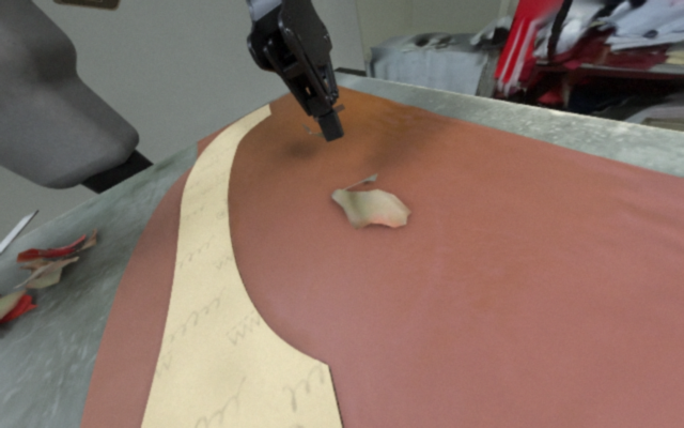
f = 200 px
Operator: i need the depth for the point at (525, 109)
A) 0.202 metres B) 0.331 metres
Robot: A)
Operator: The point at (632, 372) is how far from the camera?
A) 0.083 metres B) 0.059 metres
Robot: A)
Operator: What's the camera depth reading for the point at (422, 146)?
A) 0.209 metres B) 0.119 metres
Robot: A)
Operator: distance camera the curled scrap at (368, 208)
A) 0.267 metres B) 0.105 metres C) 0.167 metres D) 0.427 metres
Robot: C)
